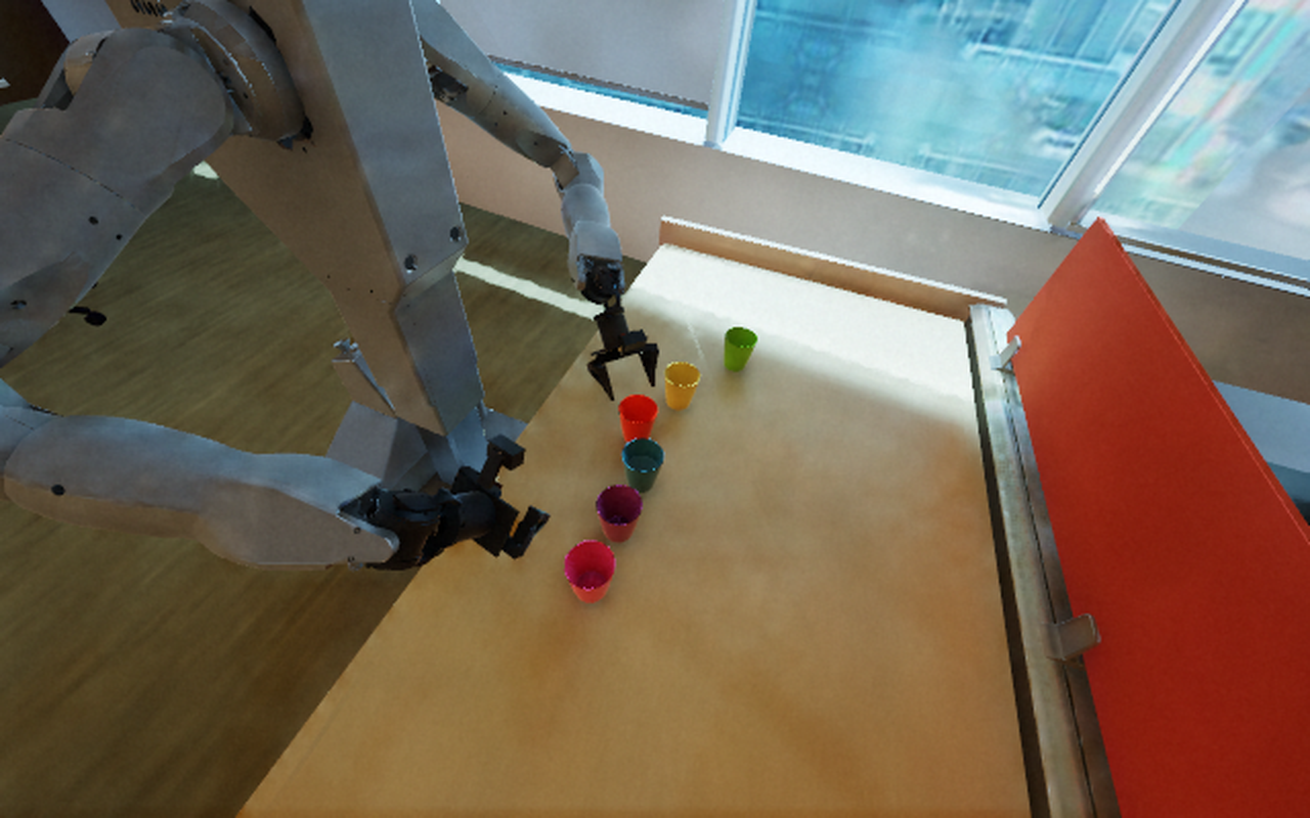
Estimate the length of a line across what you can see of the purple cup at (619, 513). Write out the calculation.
Physical span ≈ 9.5 cm
Edge pixels: (619, 485), (619, 541)
Span in pixels = 541 - 485 = 56 px
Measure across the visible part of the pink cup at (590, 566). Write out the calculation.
Physical span ≈ 9.4 cm
Edge pixels: (590, 539), (590, 603)
Span in pixels = 603 - 539 = 64 px
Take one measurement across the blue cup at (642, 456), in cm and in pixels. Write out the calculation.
Physical span ≈ 10.2 cm
Edge pixels: (642, 437), (642, 492)
Span in pixels = 492 - 437 = 55 px
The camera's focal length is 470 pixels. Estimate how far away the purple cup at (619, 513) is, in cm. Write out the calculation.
Depth = focal length · physical span / span in pixels = 470 · 9.5 / 56 = 79.7 cm
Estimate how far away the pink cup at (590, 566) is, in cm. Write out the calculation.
Depth = focal length · physical span / span in pixels = 470 · 9.4 / 64 = 69.0 cm
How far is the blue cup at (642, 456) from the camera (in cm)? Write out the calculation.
Depth = focal length · physical span / span in pixels = 470 · 10.2 / 55 = 87.2 cm
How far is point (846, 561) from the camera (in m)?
0.838
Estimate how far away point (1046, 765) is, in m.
0.625
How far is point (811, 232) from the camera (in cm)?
230.1
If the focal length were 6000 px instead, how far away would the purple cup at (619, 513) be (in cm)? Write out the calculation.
Depth = focal length · physical span / span in pixels = 6000 · 9.5 / 56 = 1017.9 cm
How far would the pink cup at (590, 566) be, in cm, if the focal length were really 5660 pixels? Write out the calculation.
Depth = focal length · physical span / span in pixels = 5660 · 9.4 / 64 = 831.3 cm
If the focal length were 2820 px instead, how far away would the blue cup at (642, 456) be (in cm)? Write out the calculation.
Depth = focal length · physical span / span in pixels = 2820 · 10.2 / 55 = 523.0 cm
